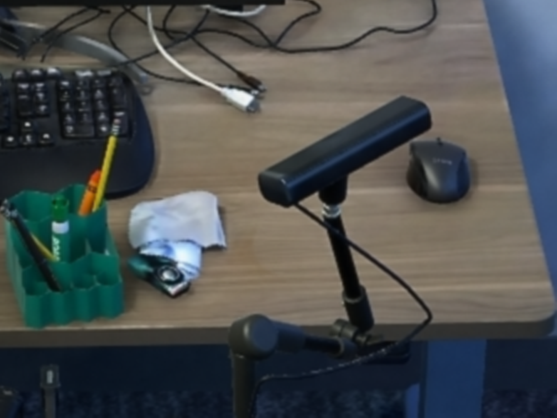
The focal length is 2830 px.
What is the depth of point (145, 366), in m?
3.95
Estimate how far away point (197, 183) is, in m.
3.14
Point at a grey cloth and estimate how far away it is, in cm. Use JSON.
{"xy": [166, 227], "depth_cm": 306.0}
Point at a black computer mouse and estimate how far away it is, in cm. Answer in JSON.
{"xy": [443, 177], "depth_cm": 309.2}
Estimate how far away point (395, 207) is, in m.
3.10
